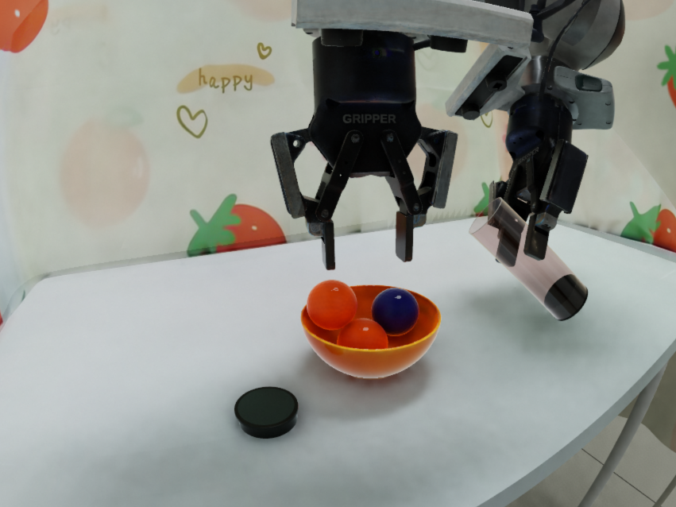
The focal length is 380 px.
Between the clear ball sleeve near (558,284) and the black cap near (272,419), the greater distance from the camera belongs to the clear ball sleeve.
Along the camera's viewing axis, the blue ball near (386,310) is 31cm out.
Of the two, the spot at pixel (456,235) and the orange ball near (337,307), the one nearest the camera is the orange ball near (337,307).
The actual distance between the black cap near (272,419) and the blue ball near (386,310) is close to 13cm.
